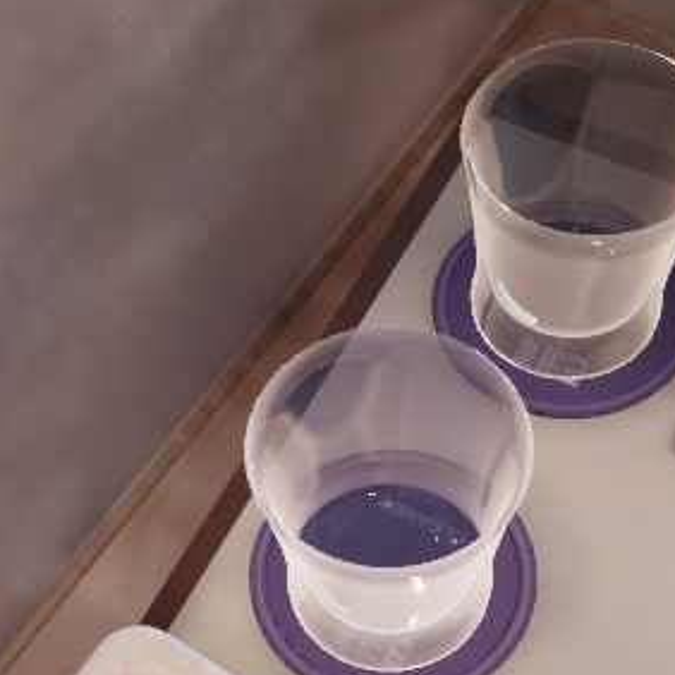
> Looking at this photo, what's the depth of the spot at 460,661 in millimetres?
458
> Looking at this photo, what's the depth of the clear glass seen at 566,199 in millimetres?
526
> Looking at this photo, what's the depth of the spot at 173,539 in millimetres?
593
